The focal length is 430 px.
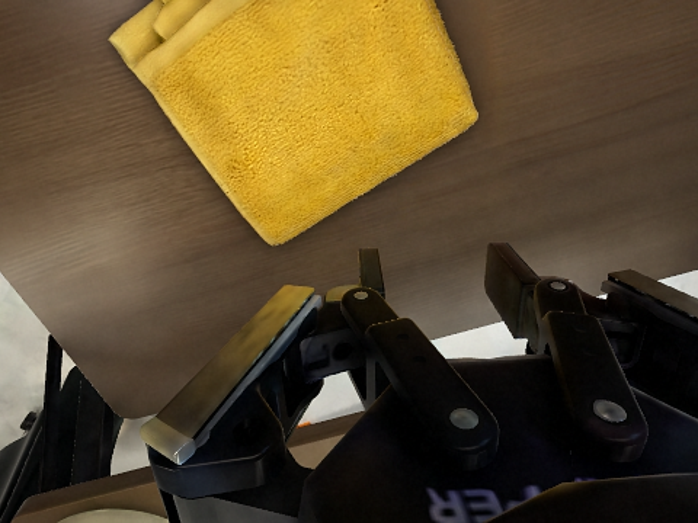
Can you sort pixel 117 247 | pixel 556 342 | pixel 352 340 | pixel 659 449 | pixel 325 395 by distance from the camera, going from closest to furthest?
pixel 659 449 < pixel 556 342 < pixel 352 340 < pixel 117 247 < pixel 325 395

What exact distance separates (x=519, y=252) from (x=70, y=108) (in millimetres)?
355

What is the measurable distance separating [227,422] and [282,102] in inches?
9.65

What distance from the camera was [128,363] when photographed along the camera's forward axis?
41.1 cm

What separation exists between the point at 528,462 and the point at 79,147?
13.81 inches

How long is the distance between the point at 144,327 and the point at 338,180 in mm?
224

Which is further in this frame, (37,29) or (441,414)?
(37,29)

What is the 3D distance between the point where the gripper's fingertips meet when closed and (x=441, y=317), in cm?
23.2

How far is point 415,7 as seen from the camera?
0.256 meters

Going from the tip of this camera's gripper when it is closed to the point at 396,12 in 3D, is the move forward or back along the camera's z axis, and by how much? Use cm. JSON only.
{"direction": "forward", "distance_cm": 8.3}

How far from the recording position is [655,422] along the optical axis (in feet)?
0.260

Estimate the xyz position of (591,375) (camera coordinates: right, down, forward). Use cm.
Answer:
(4.7, 2.2, 8.3)

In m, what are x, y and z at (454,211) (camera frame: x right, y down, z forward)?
(0.085, -0.040, 0.345)

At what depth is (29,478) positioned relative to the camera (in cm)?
79.2

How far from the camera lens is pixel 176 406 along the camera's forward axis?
3.22 inches

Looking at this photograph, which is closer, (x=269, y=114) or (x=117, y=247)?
(x=269, y=114)

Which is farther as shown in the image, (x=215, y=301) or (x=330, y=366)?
(x=215, y=301)

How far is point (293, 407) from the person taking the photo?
4.63 inches

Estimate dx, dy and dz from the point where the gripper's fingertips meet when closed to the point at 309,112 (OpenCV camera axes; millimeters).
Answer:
(-60, -100, 115)

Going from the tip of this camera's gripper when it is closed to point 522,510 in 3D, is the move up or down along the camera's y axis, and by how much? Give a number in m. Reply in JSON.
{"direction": "down", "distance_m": 0.023}

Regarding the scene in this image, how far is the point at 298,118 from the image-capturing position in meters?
0.290

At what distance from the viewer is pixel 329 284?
1.229ft

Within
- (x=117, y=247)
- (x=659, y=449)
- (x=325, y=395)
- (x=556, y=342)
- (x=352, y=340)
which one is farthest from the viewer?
(x=325, y=395)

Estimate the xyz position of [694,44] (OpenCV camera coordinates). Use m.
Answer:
(0.239, -0.150, 0.290)

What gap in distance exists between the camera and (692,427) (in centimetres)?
7.7

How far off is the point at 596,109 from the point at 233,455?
1.117ft

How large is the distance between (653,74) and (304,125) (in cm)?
24.9
